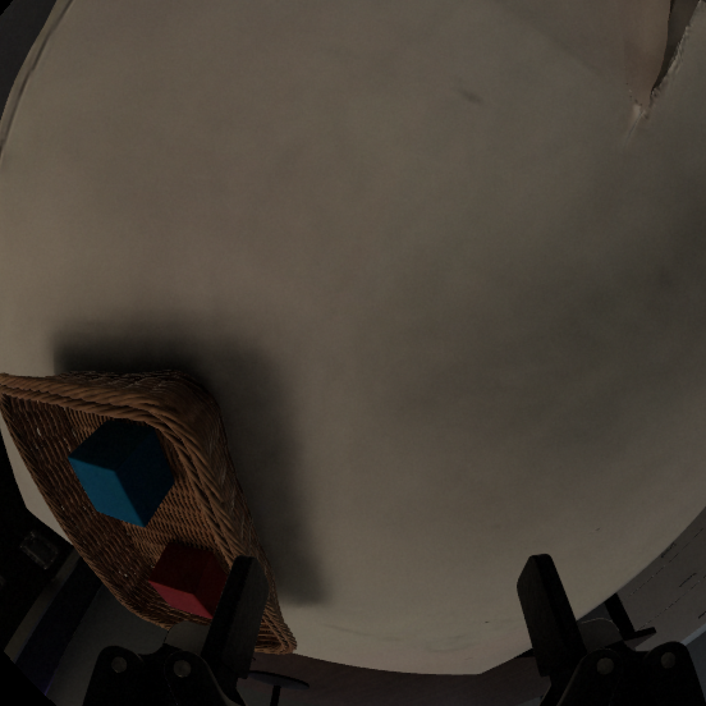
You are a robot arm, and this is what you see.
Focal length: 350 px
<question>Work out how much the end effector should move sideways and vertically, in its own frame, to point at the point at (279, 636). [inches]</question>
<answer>In the gripper's own frame, pointing the fingers straight at the point at (279, 636) calls for a shift of 3.7 in to the left and 8.0 in down.</answer>
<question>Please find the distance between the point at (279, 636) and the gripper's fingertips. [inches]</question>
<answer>8.9 in.</answer>
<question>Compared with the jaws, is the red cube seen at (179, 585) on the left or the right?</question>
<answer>Left, that's it.</answer>
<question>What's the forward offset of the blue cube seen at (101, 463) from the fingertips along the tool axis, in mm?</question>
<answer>40 mm from the fingertips.</answer>
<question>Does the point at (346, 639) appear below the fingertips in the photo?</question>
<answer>Yes.</answer>
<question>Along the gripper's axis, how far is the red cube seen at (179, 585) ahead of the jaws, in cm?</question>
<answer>I'd say 4.2 cm.</answer>
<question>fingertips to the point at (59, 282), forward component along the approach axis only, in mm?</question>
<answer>Approximately 94 mm.</answer>
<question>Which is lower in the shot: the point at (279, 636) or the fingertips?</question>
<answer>In the shot, the point at (279, 636) appears lower than the fingertips.</answer>
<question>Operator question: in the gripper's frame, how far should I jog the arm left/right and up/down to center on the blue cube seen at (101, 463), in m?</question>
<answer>Move 0.172 m to the left and 0.019 m down.</answer>
